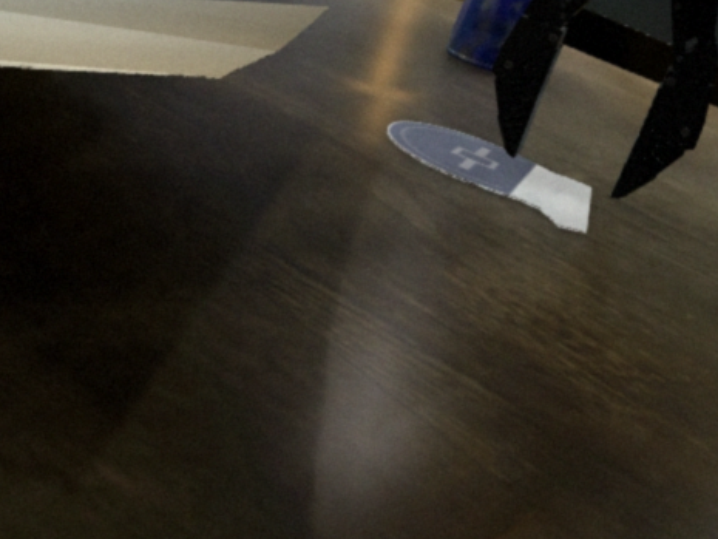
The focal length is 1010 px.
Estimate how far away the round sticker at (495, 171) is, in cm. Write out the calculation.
Actual size ≈ 12.7 cm
Opposite edges: (390, 125), (588, 212)
Size in pixels = √((588 − 390)² + (212 − 125)²) = 216 px
Distance from the camera = focal length × actual size / size in pixels = 1010 × 12.7 / 216 = 59.4 cm
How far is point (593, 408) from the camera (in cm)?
34.4
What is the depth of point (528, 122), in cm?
56.5
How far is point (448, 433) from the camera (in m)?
0.298
